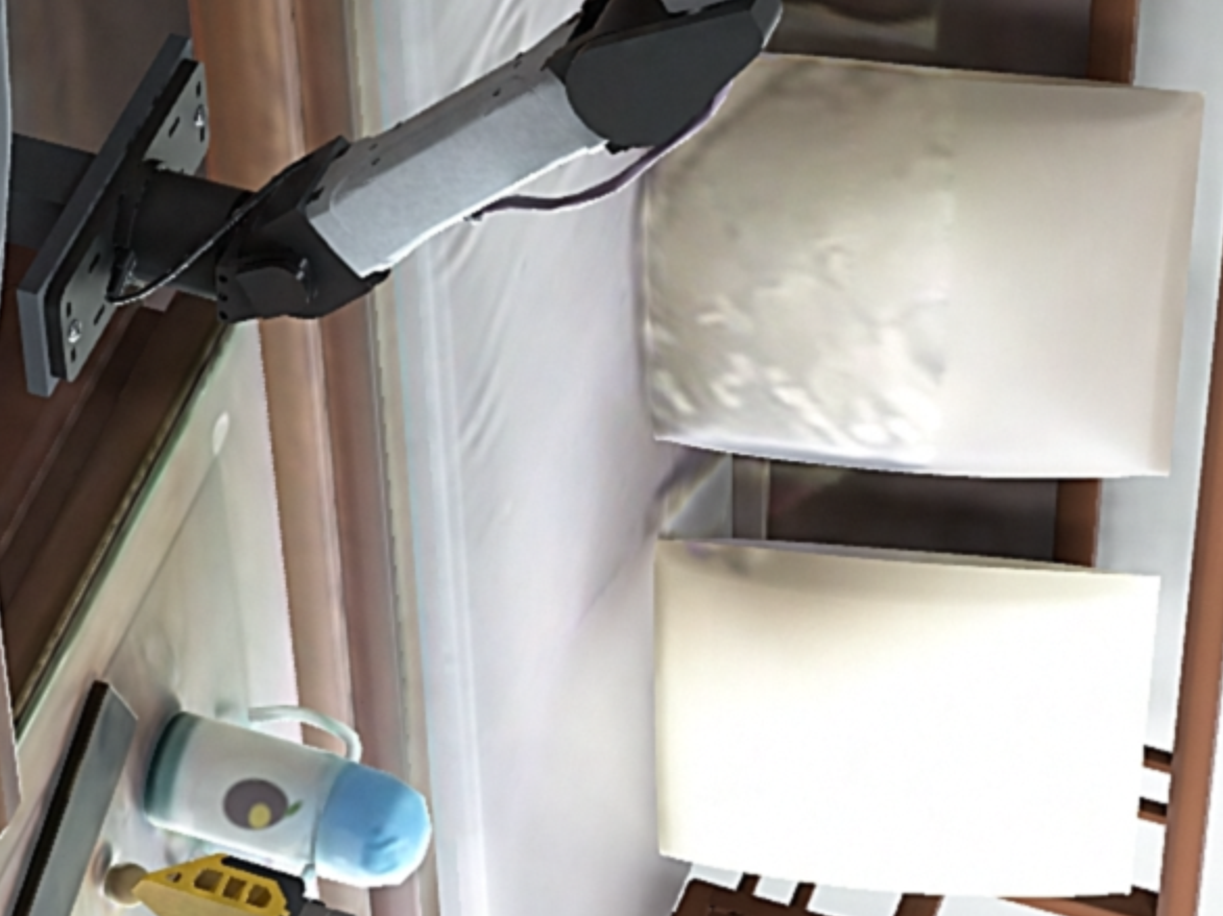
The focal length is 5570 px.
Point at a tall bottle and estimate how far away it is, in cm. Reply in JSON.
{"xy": [251, 793], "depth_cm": 324.7}
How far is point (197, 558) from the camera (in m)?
3.25
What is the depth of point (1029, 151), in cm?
423.7
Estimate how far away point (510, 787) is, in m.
4.45
